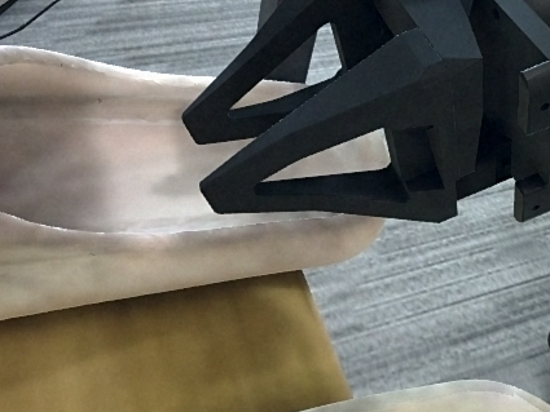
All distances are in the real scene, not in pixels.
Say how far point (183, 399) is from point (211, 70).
roughly 34.1 inches
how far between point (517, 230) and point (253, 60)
roughly 31.8 inches
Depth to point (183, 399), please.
roughly 8.9 inches
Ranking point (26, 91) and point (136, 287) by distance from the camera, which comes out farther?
point (26, 91)
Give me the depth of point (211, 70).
roughly 40.8 inches
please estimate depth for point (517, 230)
roughly 35.8 inches
